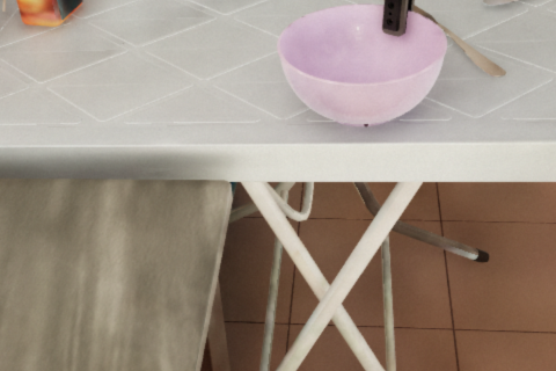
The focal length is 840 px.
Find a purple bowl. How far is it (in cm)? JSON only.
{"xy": [329, 67], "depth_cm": 81.4}
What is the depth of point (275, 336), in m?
1.538
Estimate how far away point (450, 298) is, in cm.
159.3
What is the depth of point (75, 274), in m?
0.623
